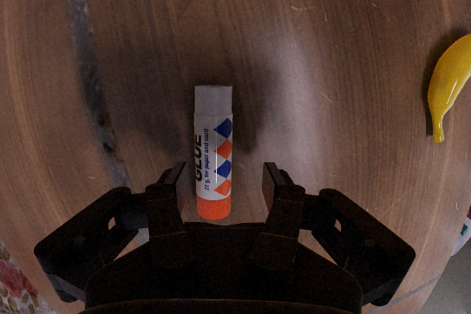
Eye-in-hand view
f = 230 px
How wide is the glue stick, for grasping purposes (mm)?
25 millimetres
